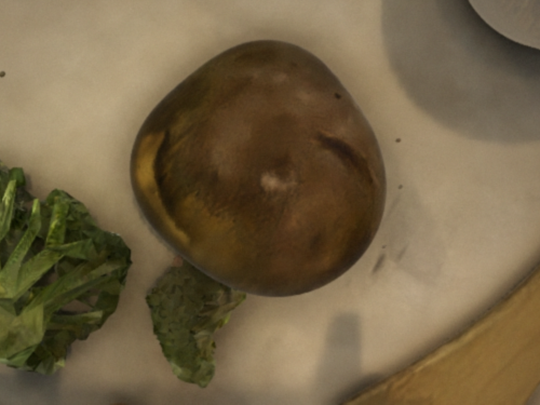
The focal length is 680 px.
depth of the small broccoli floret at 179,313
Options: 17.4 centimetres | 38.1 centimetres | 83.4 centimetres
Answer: 17.4 centimetres
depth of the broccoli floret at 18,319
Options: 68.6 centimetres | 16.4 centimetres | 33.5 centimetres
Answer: 16.4 centimetres
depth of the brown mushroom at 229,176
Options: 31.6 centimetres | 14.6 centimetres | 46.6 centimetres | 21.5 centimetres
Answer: 14.6 centimetres
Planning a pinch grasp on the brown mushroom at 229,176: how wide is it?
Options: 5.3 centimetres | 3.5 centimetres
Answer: 5.3 centimetres
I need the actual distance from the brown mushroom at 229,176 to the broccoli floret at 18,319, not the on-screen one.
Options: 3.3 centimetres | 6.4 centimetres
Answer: 6.4 centimetres
